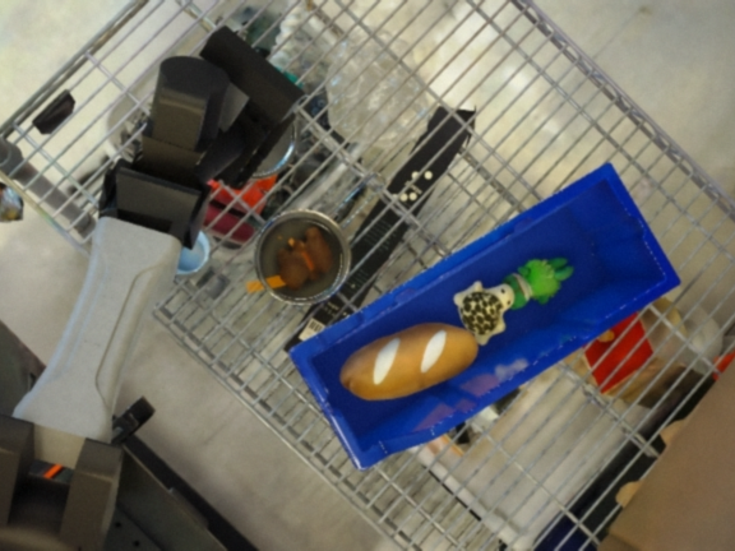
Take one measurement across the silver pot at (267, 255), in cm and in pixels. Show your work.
Physical size ≈ 7.9 cm
Endpoints: (313, 210), (345, 281)
Size in pixels = √((345 - 313)² + (281 - 210)²) = 78 px
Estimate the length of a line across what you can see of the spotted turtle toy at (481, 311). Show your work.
Physical size ≈ 6.2 cm
Endpoints: (463, 323), (513, 292)
Size in pixels = √((513 - 463)² + (323 - 292)²) = 59 px
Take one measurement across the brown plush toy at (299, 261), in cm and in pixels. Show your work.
Physical size ≈ 7.4 cm
Endpoints: (266, 280), (327, 245)
Size in pixels = √((327 - 266)² + (280 - 245)²) = 70 px
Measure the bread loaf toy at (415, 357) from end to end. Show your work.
Physical size ≈ 14.3 cm
Endpoints: (343, 385), (474, 336)
Size in pixels = √((474 - 343)² + (385 - 336)²) = 140 px
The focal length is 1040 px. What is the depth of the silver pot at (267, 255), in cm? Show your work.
Distance from the camera = focal length · physical size / size in pixels = 1040 · 7.9 / 78 = 105.3 cm
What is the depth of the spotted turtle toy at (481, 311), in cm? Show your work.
Distance from the camera = focal length · physical size / size in pixels = 1040 · 6.2 / 59 = 109.3 cm
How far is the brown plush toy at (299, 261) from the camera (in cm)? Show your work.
Distance from the camera = focal length · physical size / size in pixels = 1040 · 7.4 / 70 = 109.9 cm
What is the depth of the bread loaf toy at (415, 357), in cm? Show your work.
Distance from the camera = focal length · physical size / size in pixels = 1040 · 14.3 / 140 = 106.2 cm
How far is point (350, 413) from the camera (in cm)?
107.1
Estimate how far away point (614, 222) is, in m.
1.03
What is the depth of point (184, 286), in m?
1.07
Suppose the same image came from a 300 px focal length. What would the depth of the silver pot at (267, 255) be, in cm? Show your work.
Distance from the camera = focal length · physical size / size in pixels = 300 · 7.9 / 78 = 30.4 cm
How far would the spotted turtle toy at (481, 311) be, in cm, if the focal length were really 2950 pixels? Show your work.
Distance from the camera = focal length · physical size / size in pixels = 2950 · 6.2 / 59 = 310.0 cm
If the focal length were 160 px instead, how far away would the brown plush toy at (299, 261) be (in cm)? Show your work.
Distance from the camera = focal length · physical size / size in pixels = 160 · 7.4 / 70 = 16.9 cm
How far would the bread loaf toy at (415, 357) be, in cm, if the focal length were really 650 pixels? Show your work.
Distance from the camera = focal length · physical size / size in pixels = 650 · 14.3 / 140 = 66.4 cm
